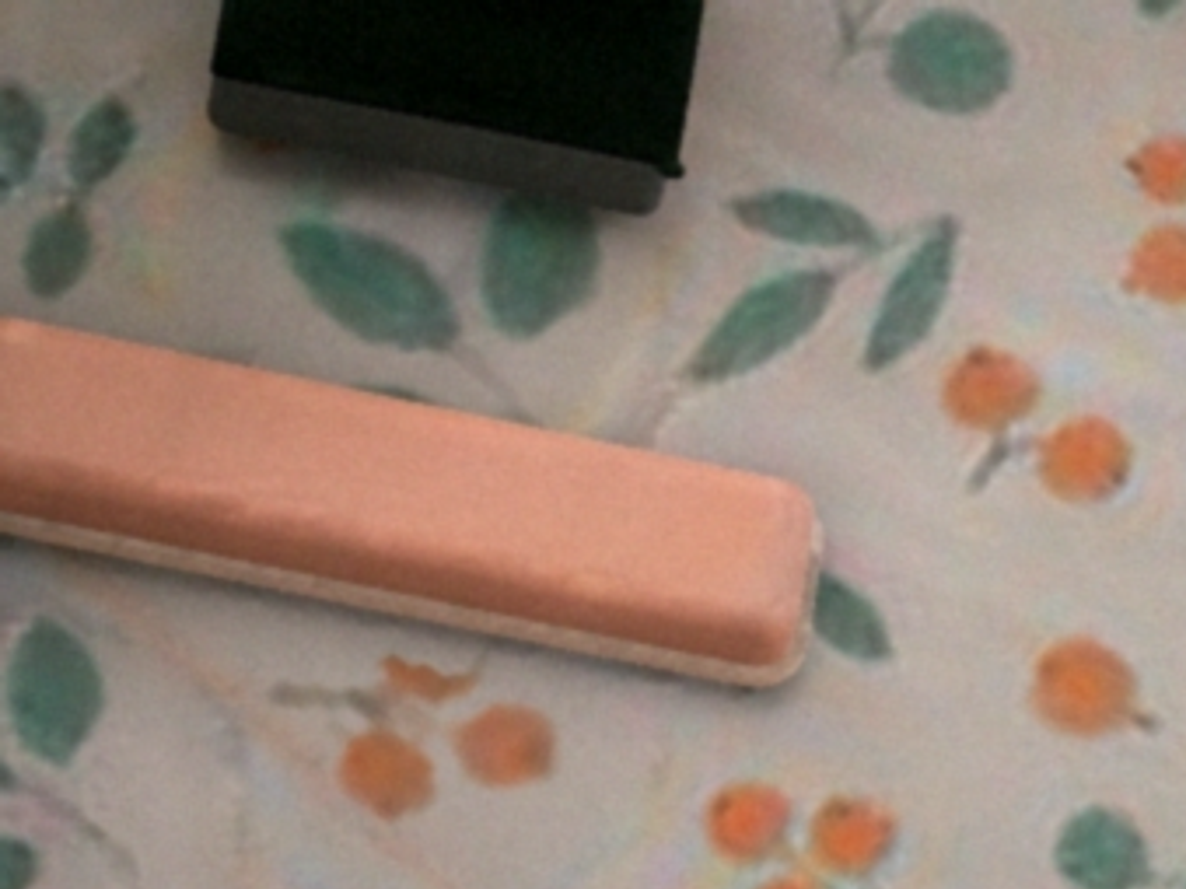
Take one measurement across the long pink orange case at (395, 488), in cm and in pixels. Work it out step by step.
Real span: about 4.4 cm
Edge pixels: (375, 587), (413, 403)
Span in the image = sqrt((413 - 375)^2 + (587 - 403)^2) = 188 px
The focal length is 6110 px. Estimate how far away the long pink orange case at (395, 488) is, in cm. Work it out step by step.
Depth = focal length * real span / span in the image = 6110 * 4.4 / 188 = 143.0 cm
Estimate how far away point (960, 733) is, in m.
1.42
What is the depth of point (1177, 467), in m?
1.46
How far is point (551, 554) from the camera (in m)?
1.39
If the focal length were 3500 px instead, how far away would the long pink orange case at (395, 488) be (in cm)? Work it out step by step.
Depth = focal length * real span / span in the image = 3500 * 4.4 / 188 = 81.9 cm
